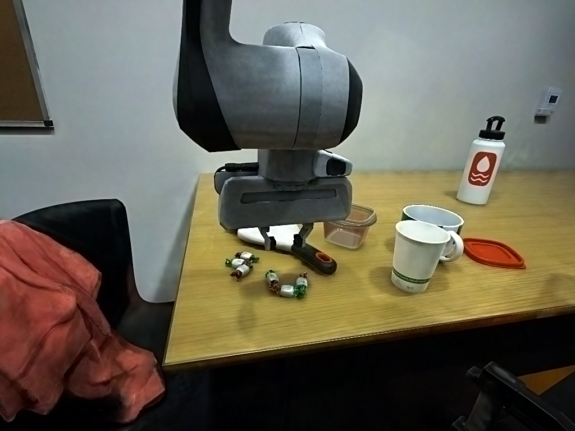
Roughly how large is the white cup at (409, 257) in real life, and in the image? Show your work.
Physical span ≈ 13.0 cm
Edges: (396, 286), (427, 222)
Span in the image = √((427 − 396)² + (286 − 222)²) = 71 px
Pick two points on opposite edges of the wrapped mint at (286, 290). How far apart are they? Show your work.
Physical span ≈ 5.5 cm
Edges: (271, 288), (304, 293)
Span in the image = √((304 − 271)² + (293 − 288)²) = 33 px
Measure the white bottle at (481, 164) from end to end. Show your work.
Physical span ≈ 21.4 cm
Edges: (469, 203), (490, 138)
Span in the image = √((490 − 469)² + (203 − 138)²) = 68 px
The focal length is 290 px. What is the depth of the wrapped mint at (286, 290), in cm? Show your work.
Distance = focal length × physical span ÷ span in the image = 290 × 5.5 ÷ 33 = 48.3 cm
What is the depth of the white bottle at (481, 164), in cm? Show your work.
Distance = focal length × physical span ÷ span in the image = 290 × 21.4 ÷ 68 = 91.3 cm
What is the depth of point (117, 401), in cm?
56.1
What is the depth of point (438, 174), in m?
1.36
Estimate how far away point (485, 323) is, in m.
0.47
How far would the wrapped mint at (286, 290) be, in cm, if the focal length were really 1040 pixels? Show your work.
Distance = focal length × physical span ÷ span in the image = 1040 × 5.5 ÷ 33 = 173.3 cm
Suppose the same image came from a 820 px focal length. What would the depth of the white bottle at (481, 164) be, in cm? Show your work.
Distance = focal length × physical span ÷ span in the image = 820 × 21.4 ÷ 68 = 258.1 cm
